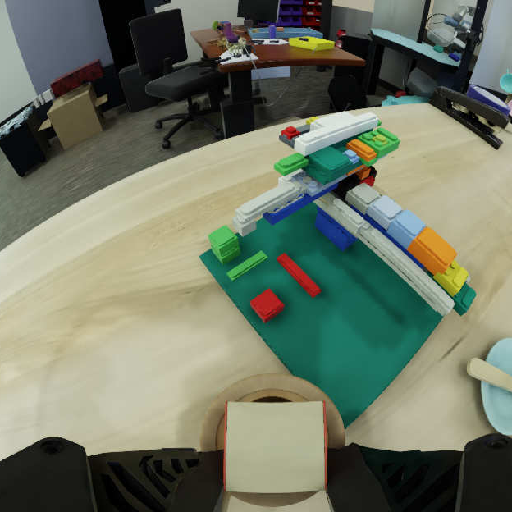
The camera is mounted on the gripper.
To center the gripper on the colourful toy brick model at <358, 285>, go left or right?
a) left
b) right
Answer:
b) right
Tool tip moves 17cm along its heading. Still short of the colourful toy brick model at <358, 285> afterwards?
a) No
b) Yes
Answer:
a) No
